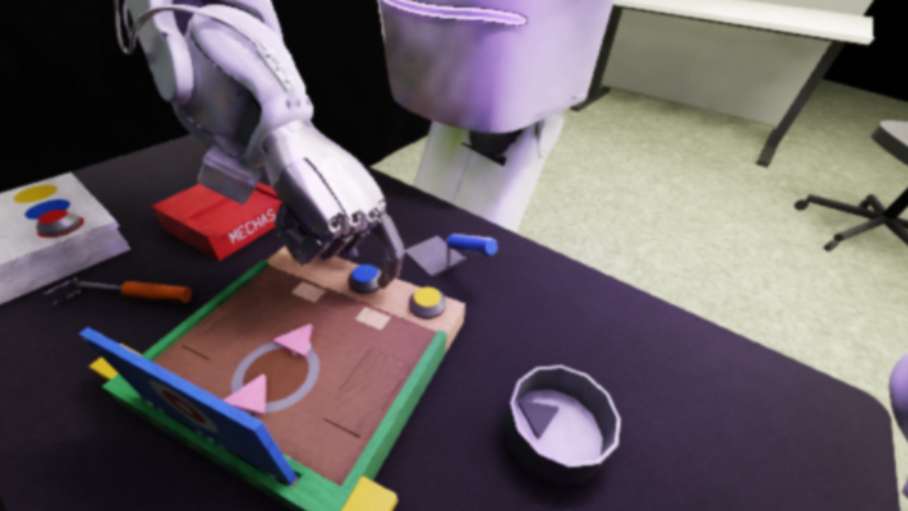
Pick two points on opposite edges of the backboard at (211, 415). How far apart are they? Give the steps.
Real size ~ 17.7 cm
Edges: (86, 341), (285, 459)
Apparent size = sqrt((285 - 86)**2 + (459 - 341)**2) = 231 px
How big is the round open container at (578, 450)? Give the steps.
Real size ~ 10.6 cm
Edges: (543, 480), (581, 372)
Apparent size = sqrt((581 - 543)**2 + (480 - 372)**2) = 114 px
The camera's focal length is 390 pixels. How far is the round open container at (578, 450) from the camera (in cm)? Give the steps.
Depth = focal length * real size / apparent size = 390 * 10.6 / 114 = 36.3 cm
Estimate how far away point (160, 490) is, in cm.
33.5
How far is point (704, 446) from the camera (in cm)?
38.1
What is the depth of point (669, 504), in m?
0.342
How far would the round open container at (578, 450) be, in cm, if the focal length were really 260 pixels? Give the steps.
Depth = focal length * real size / apparent size = 260 * 10.6 / 114 = 24.2 cm
